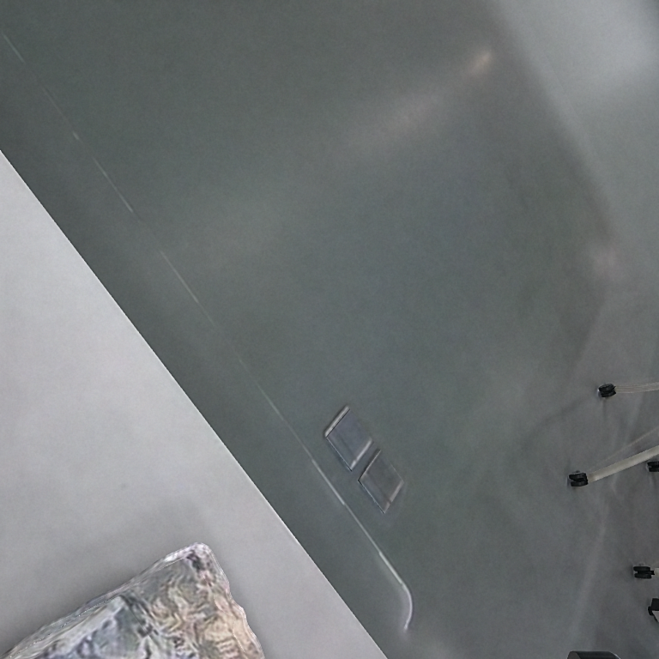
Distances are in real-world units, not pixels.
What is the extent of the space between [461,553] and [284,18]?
1595 millimetres

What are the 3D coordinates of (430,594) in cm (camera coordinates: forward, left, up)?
(154.1, -25.7, -67.4)

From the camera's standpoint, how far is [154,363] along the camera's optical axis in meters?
0.388

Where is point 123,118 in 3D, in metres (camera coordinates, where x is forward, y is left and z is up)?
(1.306, 0.445, 0.455)

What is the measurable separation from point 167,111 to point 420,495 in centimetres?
114.6

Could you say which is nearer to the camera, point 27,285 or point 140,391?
point 27,285

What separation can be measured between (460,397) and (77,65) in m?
1.326

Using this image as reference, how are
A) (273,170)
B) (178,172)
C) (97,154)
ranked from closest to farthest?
(97,154) < (178,172) < (273,170)

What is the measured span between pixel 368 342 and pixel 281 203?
433 millimetres

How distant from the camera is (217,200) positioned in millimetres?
1419

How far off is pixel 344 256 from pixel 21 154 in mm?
819

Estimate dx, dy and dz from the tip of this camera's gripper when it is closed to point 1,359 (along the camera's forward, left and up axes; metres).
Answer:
(0.228, 0.169, 0.029)

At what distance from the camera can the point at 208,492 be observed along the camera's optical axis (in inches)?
15.34

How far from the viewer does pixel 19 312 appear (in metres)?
0.342

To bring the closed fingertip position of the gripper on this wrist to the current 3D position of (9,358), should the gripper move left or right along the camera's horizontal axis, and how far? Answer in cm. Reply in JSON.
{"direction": "left", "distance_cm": 16.6}

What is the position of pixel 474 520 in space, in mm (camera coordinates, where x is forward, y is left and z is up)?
(1731, -413, -546)

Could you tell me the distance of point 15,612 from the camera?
304 millimetres

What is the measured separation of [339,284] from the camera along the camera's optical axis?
63.66 inches

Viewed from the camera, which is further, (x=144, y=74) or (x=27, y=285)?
(x=144, y=74)

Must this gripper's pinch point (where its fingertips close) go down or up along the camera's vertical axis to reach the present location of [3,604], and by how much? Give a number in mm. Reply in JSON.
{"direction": "down", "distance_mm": 91}

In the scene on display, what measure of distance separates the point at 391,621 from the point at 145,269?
99.0 cm

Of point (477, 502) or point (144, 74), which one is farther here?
point (477, 502)

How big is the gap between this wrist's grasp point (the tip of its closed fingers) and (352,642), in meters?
0.377

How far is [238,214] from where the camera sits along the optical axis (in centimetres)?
145.0

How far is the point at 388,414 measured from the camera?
1.611m

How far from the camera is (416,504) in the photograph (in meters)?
1.593

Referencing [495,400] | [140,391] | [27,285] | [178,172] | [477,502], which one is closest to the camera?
[27,285]
